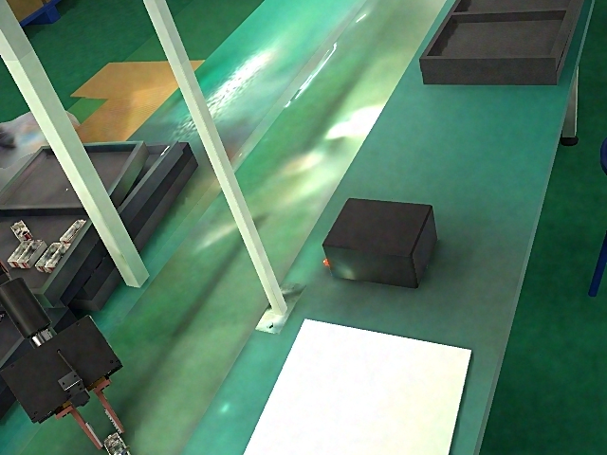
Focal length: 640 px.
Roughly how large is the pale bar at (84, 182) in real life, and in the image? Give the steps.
Real span ≈ 44.1 cm
Opposite edges: (20, 59), (138, 287)
Apparent span = √((138 − 20)² + (287 − 59)²) = 257 px
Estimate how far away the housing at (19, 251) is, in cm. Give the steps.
Real span ≈ 5.9 cm
Opposite edges: (11, 267), (26, 239)
Apparent span = √((26 − 11)² + (267 − 239)²) = 32 px
Depth = focal length × real span ÷ apparent span = 640 × 5.9 ÷ 32 = 118.0 cm
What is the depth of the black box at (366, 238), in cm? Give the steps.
Real span ≈ 17.2 cm
Opposite edges: (328, 233), (433, 248)
Apparent span = √((433 − 328)² + (248 − 233)²) = 106 px
Depth = focal length × real span ÷ apparent span = 640 × 17.2 ÷ 106 = 103.8 cm
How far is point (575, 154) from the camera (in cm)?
214.3
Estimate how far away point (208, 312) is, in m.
1.08
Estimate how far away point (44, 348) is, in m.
0.90
